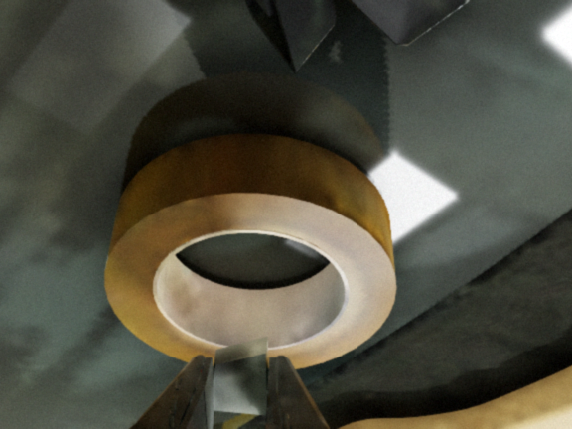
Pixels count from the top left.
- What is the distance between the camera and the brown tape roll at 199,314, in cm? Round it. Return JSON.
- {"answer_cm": 16}
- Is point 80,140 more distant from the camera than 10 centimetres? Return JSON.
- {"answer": true}
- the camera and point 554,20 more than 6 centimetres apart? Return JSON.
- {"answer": true}
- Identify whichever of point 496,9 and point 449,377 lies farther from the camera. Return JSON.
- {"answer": "point 449,377"}
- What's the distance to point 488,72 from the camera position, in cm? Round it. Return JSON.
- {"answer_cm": 13}
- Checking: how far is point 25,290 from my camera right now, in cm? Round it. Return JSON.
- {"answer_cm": 18}
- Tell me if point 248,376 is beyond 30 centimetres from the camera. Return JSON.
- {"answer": false}
